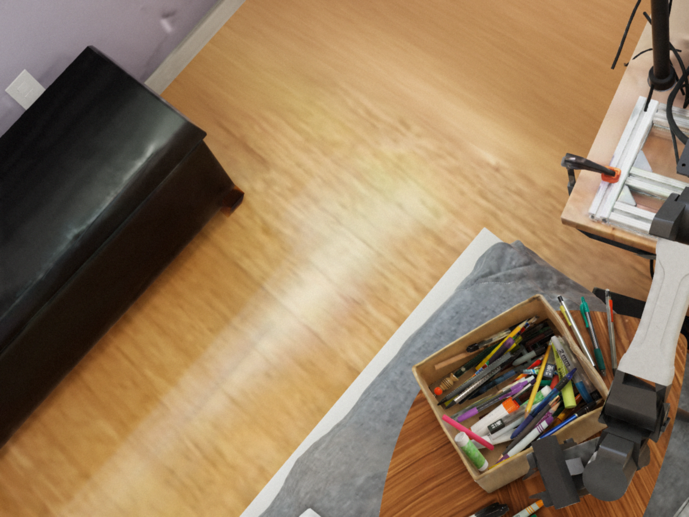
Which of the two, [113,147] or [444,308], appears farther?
[113,147]

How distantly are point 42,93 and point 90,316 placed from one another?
1.993ft

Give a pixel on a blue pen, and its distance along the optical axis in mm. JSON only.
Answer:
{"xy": [541, 406], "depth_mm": 1617}

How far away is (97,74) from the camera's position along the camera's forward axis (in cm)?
284.5

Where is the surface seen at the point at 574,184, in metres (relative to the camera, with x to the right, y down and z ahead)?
(0.442, -0.141, 2.078)

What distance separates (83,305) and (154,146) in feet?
1.554

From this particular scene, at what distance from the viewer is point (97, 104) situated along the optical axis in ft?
9.209

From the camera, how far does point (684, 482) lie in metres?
2.016

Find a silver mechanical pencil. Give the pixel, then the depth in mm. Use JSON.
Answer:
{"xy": [586, 351], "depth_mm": 1682}

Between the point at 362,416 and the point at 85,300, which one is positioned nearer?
the point at 362,416

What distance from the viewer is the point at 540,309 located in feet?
5.515

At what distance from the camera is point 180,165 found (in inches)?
109.50

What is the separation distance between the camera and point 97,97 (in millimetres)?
2815

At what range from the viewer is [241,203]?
3090 millimetres

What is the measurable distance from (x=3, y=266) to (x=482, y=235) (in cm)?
119.4

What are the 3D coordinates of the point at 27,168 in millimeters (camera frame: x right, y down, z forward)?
(-821, -232, 2790)

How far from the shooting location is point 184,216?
295.3 centimetres

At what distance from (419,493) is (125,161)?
1.375 metres
